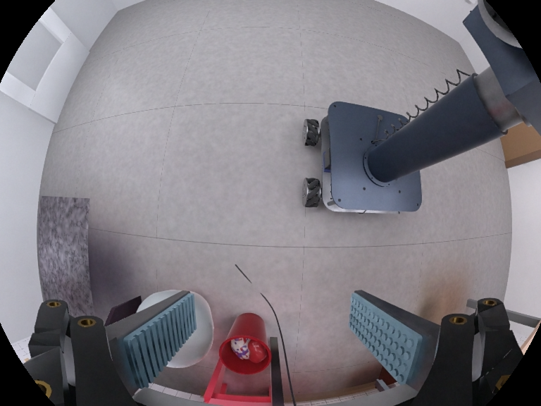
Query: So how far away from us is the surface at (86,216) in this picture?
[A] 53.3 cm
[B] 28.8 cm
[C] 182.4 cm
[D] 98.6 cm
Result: [D] 98.6 cm
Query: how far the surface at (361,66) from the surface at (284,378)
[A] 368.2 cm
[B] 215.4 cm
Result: [B] 215.4 cm
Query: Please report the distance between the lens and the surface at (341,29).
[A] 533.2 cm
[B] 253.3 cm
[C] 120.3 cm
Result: [C] 120.3 cm
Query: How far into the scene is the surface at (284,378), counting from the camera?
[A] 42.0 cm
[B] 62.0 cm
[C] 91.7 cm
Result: [C] 91.7 cm
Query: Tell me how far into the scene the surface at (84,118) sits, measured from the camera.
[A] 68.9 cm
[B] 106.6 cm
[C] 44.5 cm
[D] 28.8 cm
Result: [B] 106.6 cm
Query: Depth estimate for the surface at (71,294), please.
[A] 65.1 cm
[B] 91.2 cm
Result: [B] 91.2 cm
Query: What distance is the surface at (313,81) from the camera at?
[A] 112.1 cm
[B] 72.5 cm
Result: [A] 112.1 cm
